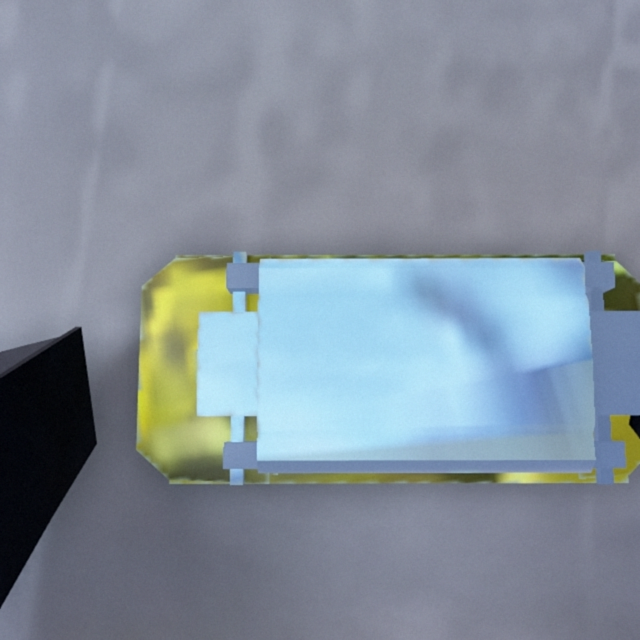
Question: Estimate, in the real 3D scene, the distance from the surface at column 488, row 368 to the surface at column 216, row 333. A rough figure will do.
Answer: Straight-line distance, the surface at column 488, row 368 to the surface at column 216, row 333: 3 centimetres.

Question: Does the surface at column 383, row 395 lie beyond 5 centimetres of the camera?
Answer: yes

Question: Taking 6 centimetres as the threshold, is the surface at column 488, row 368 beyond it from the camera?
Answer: yes

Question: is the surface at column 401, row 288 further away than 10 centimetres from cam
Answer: no

